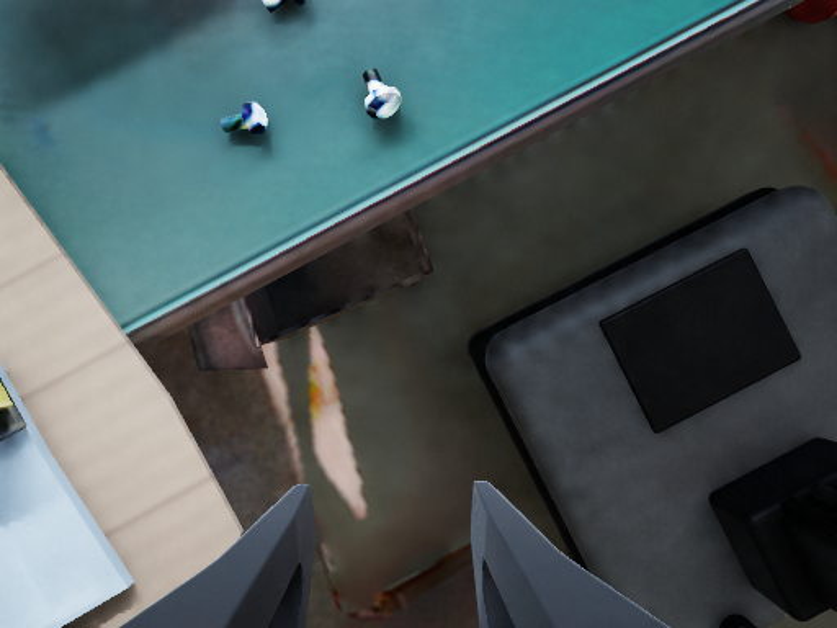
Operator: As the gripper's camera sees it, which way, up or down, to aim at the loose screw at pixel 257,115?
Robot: up
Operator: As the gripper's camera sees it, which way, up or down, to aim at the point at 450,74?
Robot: up
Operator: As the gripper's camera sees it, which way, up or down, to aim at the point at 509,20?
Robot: up
